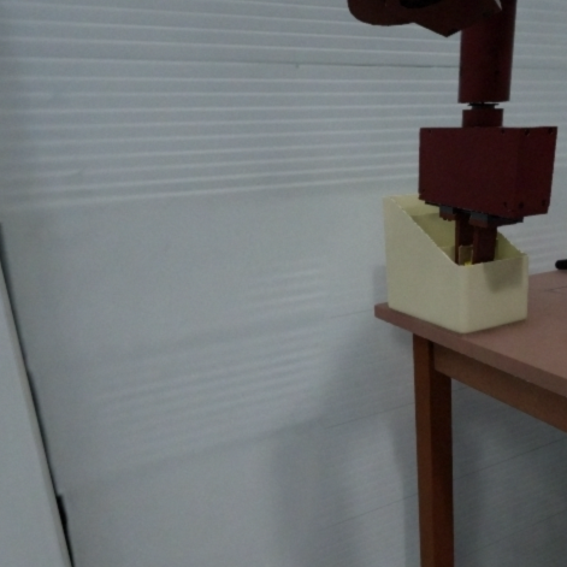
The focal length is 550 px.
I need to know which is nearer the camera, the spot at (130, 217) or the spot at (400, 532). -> That would be the spot at (130, 217).
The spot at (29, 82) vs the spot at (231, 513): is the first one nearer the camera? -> Yes
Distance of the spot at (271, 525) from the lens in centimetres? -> 72.4 cm, roughly.
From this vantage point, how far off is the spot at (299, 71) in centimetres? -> The camera is 64.6 cm from the spot at (299, 71).
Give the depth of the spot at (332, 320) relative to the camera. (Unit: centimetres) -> Estimated at 71.1 cm.
